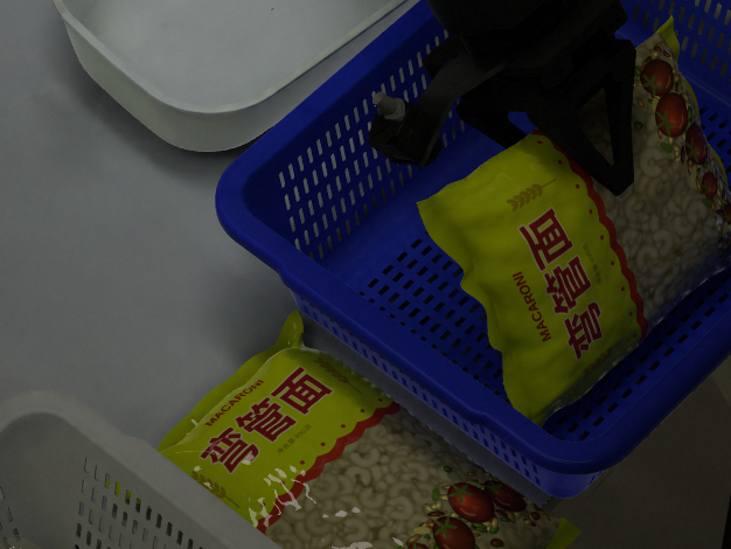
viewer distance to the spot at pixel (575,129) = 1.7 metres
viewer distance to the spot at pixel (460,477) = 1.7 metres
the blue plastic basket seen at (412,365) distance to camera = 1.6 metres
